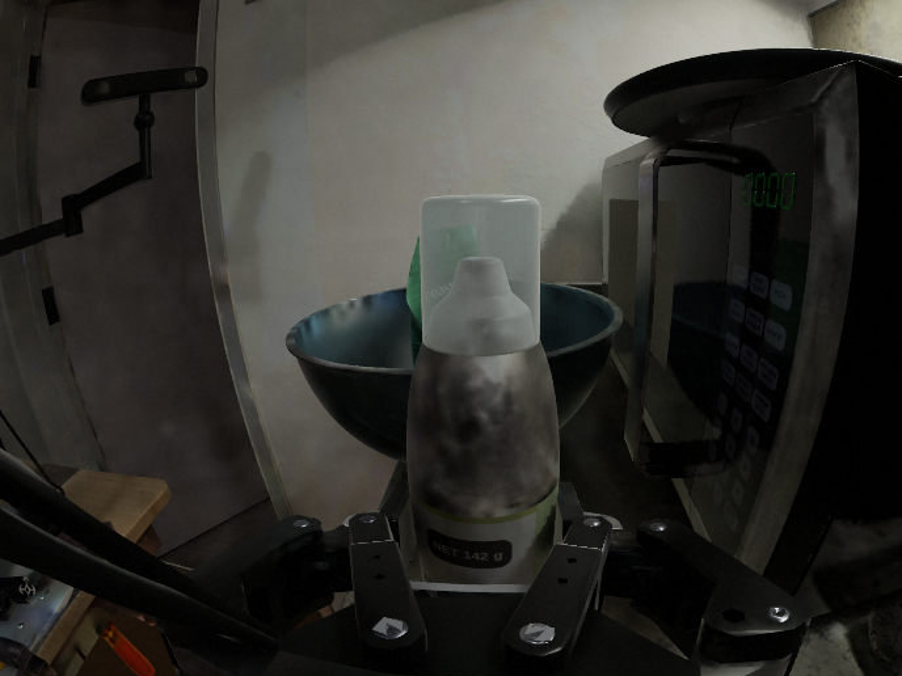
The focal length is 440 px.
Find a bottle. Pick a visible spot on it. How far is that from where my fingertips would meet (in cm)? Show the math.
Where the fingertips would meet: pixel (485, 503), depth ~ 16.8 cm
Bottle: pixel (513, 476), depth ~ 12.3 cm
Forward = object depth - fingertip depth = 12.3 - 16.8 = -4.5 cm
Right of the fingertips ~ 1.0 cm
Down from the fingertips ~ -2.1 cm
Total distance = sqrt(forward**2 + right**2 + down**2) = sqrt((-4.5)**2 + 1.0**2 + (-2.1)**2) = 5.1 cm
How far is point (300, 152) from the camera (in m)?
0.554
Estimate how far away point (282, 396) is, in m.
0.716
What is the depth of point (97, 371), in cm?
100.3
